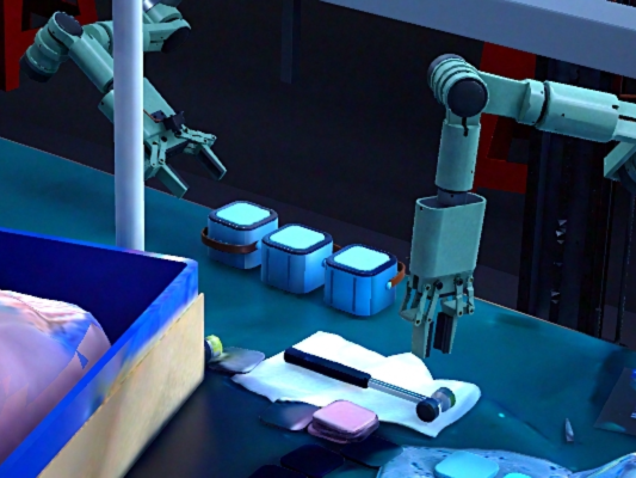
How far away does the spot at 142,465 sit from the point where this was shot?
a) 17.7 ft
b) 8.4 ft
b)
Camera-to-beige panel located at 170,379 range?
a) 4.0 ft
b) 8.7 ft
b)
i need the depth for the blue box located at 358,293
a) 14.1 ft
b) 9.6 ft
b)
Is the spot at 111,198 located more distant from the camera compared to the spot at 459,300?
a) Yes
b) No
a)
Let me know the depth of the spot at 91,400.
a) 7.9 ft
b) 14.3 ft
a)
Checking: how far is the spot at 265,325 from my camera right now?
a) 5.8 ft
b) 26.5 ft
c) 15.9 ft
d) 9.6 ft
d)
